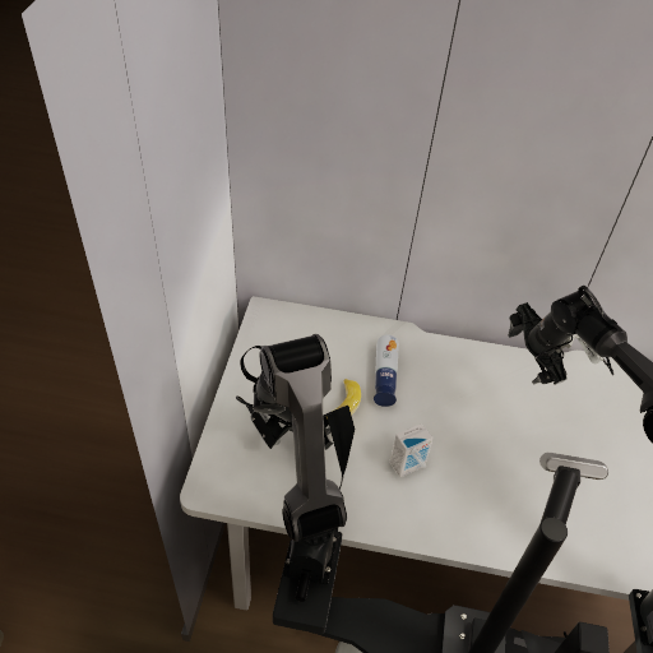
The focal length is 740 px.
The camera is separated from the spot at x=254, y=643 by 2.00 m.
The camera is separated from the spot at x=214, y=197 by 1.49 m.
The camera is separated from the spot at x=593, y=97 by 1.30 m.
